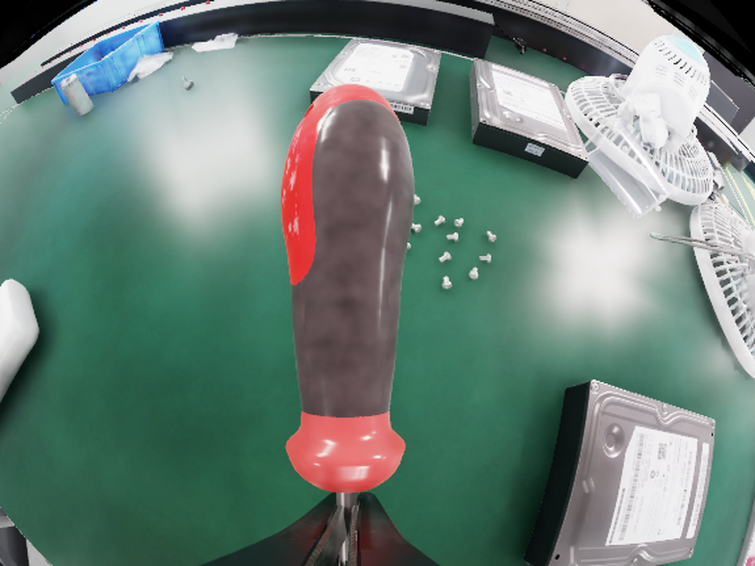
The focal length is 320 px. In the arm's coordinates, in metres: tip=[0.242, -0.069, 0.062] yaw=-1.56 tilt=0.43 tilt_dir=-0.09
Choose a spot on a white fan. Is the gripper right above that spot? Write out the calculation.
White fan: pixel (709, 217)
Where the gripper would land: (351, 478)
Offset right in the image ≈ 0.365 m
Offset up in the image ≈ 0.188 m
Image right, in the arm's axes = (cos(yaw), sin(yaw)) = (cos(-1.56), sin(-1.56)) = (0.011, -1.000)
Image up, in the arm's axes = (-sin(yaw), cos(yaw)) = (1.000, 0.011)
Move = offset right × image right + offset up × image up = 0.365 × (0.011, -1.000) + 0.188 × (1.000, 0.011) = (0.192, -0.363) m
New position = tip + move = (0.242, -0.069) + (0.192, -0.363) = (0.434, -0.432) m
Length of the move = √(0.192² + (-0.363)²) = 0.411 m
Lined up (within 0.02 m)? 0.411 ≥ 0.02, so no
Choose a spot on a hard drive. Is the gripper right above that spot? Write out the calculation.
Hard drive: pixel (507, 97)
Where the gripper would land: (351, 478)
Offset right in the image ≈ 0.127 m
Offset up in the image ≈ 0.281 m
Image right, in the arm's axes = (cos(yaw), sin(yaw)) = (cos(-1.56), sin(-1.56)) = (0.011, -1.000)
Image up, in the arm's axes = (-sin(yaw), cos(yaw)) = (1.000, 0.011)
Move = offset right × image right + offset up × image up = 0.127 × (0.011, -1.000) + 0.281 × (1.000, 0.011) = (0.282, -0.124) m
New position = tip + move = (0.242, -0.069) + (0.282, -0.124) = (0.524, -0.193) m
Length of the move = √(0.282² + (-0.124)²) = 0.308 m
Lined up (within 0.02 m)? 0.308 ≥ 0.02, so no
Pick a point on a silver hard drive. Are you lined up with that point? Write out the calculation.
Silver hard drive: pixel (633, 493)
Where the gripper would land: (351, 478)
Offset right in the image ≈ 0.148 m
Offset up in the image ≈ -0.026 m
Image right, in the arm's axes = (cos(yaw), sin(yaw)) = (cos(-1.56), sin(-1.56)) = (0.011, -1.000)
Image up, in the arm's axes = (-sin(yaw), cos(yaw)) = (1.000, 0.011)
Move = offset right × image right + offset up × image up = 0.148 × (0.011, -1.000) + (-0.026) × (1.000, 0.011) = (-0.024, -0.148) m
New position = tip + move = (0.242, -0.069) + (-0.024, -0.148) = (0.218, -0.217) m
Length of the move = √((-0.024)² + (-0.148)²) = 0.150 m
Lined up (within 0.02 m)? 0.150 ≥ 0.02, so no
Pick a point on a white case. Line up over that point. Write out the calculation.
White case: pixel (13, 310)
Where the gripper would land: (351, 478)
Offset right in the image ≈ -0.247 m
Offset up in the image ≈ 0.069 m
Image right, in the arm's axes = (cos(yaw), sin(yaw)) = (cos(-1.56), sin(-1.56)) = (0.011, -1.000)
Image up, in the arm's axes = (-sin(yaw), cos(yaw)) = (1.000, 0.011)
Move = offset right × image right + offset up × image up = -0.247 × (0.011, -1.000) + 0.069 × (1.000, 0.011) = (0.066, 0.248) m
New position = tip + move = (0.242, -0.069) + (0.066, 0.248) = (0.308, 0.179) m
Length of the move = √(0.066² + 0.248²) = 0.257 m
Lined up before moving (within 0.02 m)? 0.257 ≥ 0.02, so no
